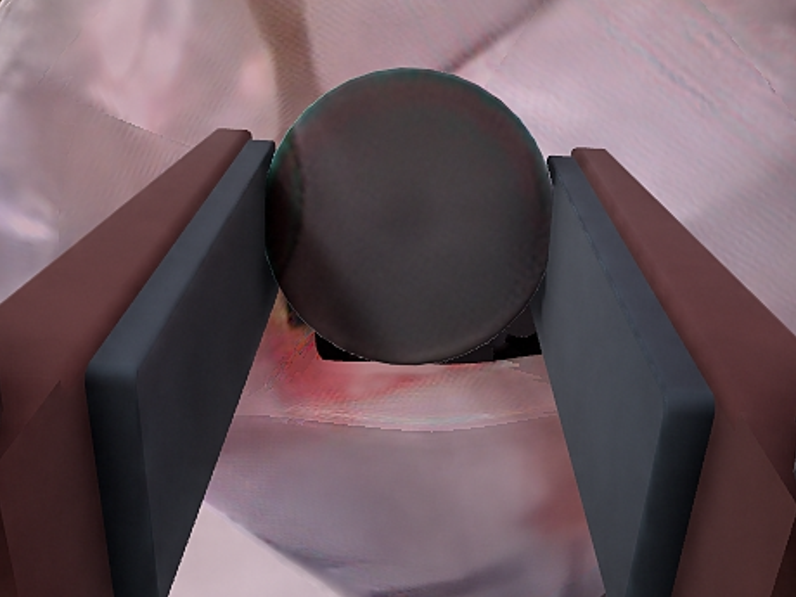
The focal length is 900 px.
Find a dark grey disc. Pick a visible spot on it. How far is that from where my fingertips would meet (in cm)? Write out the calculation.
Where the fingertips would meet: at (407, 228), depth ~ 11.0 cm
Dark grey disc: at (372, 170), depth ~ 9.9 cm
Forward = object depth - fingertip depth = 9.9 - 11.0 = -1.1 cm
Right of the fingertips ~ -0.4 cm
Down from the fingertips ~ -0.5 cm
Distance = sqrt(forward**2 + right**2 + down**2) = sqrt((-1.1)**2 + (-0.4)**2 + (-0.5)**2) = 1.3 cm
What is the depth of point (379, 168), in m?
0.099
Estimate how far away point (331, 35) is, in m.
0.328
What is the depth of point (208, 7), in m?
0.301
